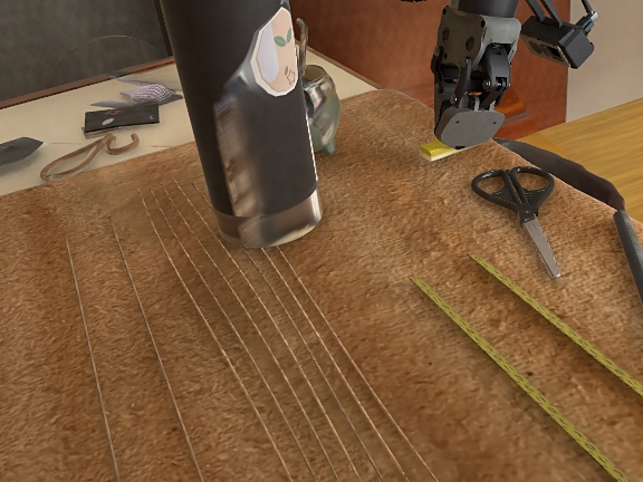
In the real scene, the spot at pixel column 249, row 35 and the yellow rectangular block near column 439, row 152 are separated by 22.8cm, point to point.
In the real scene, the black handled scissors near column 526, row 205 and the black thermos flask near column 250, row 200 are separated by 22.4cm, point to point.
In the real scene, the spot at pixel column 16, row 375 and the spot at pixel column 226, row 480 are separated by 20.2cm, point to point.
